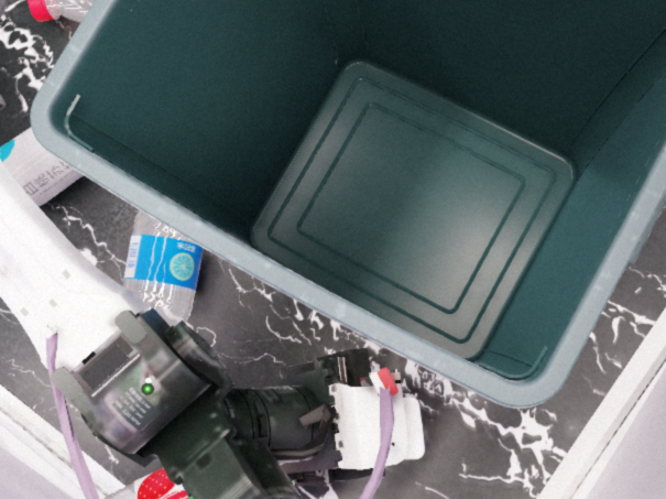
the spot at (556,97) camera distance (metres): 0.66
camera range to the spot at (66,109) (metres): 0.46
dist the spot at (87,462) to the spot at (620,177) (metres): 0.56
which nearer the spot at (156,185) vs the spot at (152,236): spot at (156,185)
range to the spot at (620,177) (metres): 0.46
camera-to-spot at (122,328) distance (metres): 0.51
